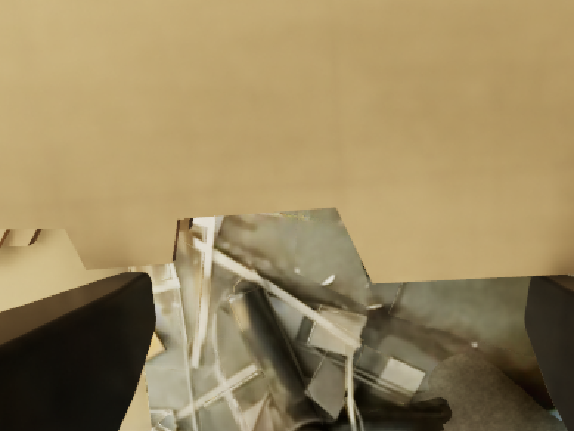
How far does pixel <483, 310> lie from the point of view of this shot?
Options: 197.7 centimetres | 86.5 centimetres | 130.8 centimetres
86.5 centimetres
